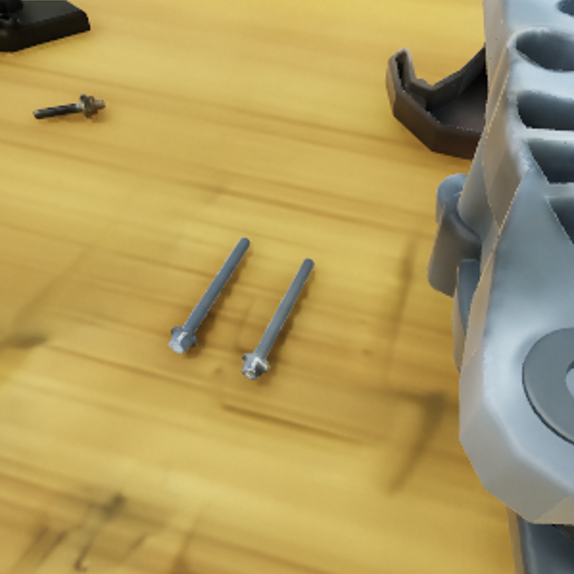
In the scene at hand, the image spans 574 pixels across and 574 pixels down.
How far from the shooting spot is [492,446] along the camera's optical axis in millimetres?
71

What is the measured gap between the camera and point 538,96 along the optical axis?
113 mm

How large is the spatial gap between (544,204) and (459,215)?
60 mm

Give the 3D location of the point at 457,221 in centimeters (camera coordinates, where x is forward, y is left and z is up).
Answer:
(15.1, -4.6, 1.6)

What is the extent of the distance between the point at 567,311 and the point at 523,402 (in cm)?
1.7

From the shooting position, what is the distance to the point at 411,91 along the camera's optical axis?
0.277m

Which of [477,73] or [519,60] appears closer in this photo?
[519,60]

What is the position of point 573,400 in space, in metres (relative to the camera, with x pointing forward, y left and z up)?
(0.068, -0.036, -0.014)

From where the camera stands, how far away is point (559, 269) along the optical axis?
0.275 ft

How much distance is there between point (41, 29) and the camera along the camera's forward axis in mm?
327

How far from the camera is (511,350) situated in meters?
0.075

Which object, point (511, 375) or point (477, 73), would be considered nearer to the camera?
point (511, 375)

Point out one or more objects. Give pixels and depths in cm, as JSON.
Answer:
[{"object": "through bolt", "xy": [191, 327], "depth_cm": 20.5}]

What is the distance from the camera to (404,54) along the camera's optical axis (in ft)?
0.920

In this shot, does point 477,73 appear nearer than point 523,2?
No

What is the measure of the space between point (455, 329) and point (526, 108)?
2.33 inches

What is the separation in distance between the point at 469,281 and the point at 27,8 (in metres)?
0.303

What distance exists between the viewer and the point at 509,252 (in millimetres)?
86
